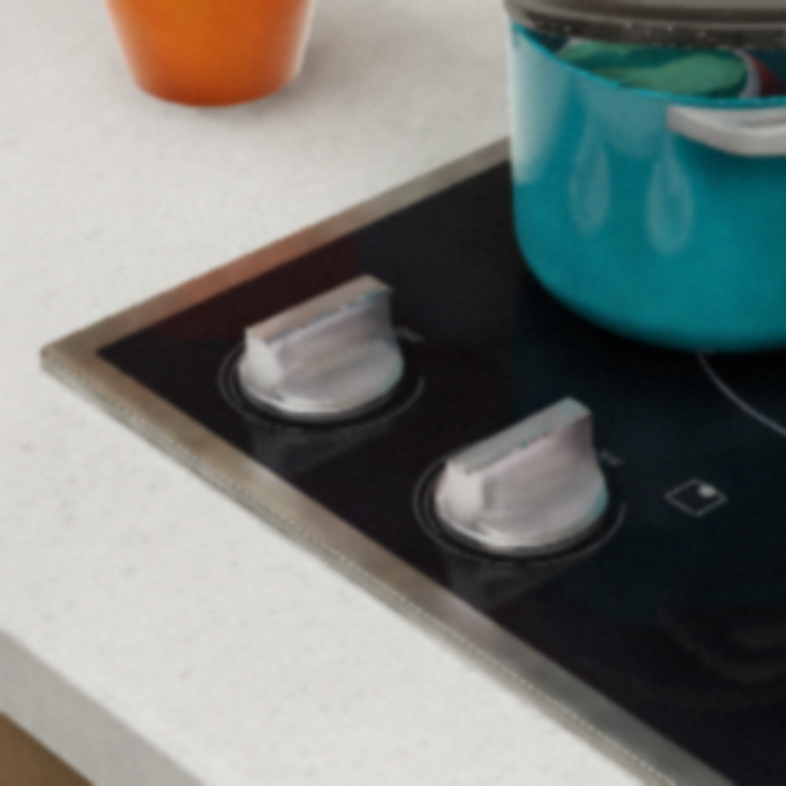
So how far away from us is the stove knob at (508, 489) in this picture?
Maybe 839 millimeters.
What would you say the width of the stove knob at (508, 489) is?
My estimate is 41 millimeters.
